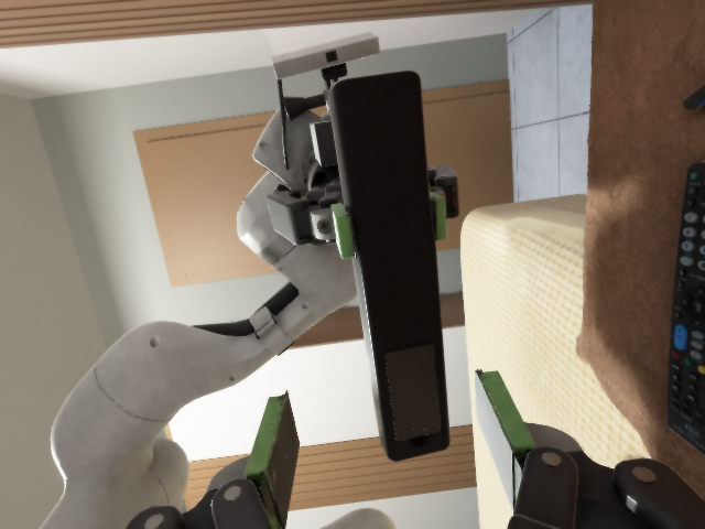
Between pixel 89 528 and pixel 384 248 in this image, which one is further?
pixel 89 528

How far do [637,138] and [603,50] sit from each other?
9.0cm

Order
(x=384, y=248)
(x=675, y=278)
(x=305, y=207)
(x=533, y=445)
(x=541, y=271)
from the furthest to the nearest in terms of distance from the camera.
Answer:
(x=541, y=271) > (x=675, y=278) > (x=305, y=207) > (x=384, y=248) > (x=533, y=445)

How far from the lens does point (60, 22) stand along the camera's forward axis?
1.157 metres

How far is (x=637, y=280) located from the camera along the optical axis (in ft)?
1.134

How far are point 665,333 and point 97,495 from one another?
55.4 centimetres

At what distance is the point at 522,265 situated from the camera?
0.785 metres

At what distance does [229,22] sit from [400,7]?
20.97 inches

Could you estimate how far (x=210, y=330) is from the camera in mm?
533

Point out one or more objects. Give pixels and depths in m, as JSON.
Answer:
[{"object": "black tv remote", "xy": [394, 251], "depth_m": 0.213}]

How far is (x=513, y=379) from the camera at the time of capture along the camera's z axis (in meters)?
0.902

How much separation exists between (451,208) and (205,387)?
1.162ft

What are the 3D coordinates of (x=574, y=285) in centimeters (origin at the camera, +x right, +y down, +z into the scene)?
(33.0, 3.2, 59.7)

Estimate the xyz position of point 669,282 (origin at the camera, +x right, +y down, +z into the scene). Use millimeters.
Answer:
(245, 14, 310)

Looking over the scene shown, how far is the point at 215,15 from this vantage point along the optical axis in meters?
1.195

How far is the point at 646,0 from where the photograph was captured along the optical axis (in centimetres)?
29.6

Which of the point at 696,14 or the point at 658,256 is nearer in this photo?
the point at 696,14

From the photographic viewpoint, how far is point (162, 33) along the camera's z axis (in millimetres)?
1301
